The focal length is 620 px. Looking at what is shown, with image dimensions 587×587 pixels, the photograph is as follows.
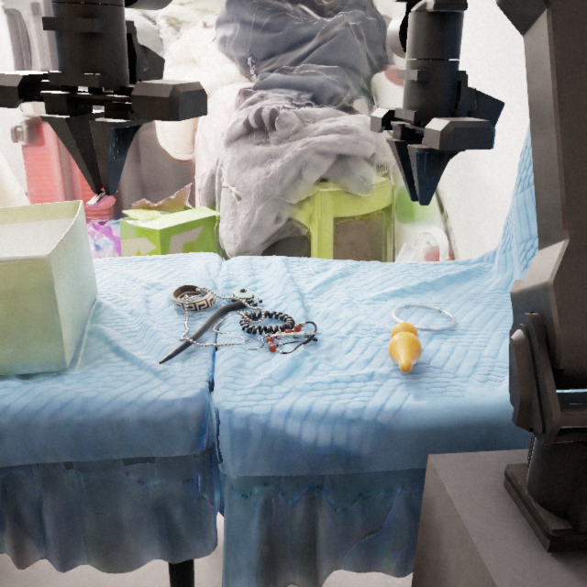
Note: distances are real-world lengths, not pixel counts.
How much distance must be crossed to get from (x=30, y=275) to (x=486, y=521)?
0.395 meters

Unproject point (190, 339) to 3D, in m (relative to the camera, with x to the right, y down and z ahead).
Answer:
(-0.097, 0.044, 0.588)

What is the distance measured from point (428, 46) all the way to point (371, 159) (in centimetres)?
47.4

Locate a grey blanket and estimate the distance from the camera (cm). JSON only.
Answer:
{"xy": [293, 144], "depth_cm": 109.9}

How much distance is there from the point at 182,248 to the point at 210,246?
0.084 m

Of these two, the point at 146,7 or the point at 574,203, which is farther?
the point at 146,7

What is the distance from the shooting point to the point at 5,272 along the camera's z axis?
0.514 meters

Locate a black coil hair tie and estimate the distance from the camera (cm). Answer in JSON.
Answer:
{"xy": [288, 318], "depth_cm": 65.1}

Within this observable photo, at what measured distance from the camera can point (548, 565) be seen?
0.364m

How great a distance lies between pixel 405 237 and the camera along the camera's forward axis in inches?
47.37

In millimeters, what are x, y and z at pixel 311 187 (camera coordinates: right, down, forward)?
(31, -185, 1092)

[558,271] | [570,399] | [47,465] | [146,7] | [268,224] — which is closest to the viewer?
[558,271]

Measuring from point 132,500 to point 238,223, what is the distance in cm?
68.6

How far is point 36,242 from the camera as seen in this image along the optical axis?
0.678m

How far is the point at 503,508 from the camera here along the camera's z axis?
0.407 m

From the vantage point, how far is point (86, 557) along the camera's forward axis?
562 mm

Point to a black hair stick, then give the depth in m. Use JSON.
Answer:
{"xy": [238, 305], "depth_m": 0.671}

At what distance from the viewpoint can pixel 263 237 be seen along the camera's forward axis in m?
1.125

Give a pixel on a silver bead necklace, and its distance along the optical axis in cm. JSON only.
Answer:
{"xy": [186, 297], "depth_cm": 65.8}

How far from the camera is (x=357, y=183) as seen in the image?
43.83 inches
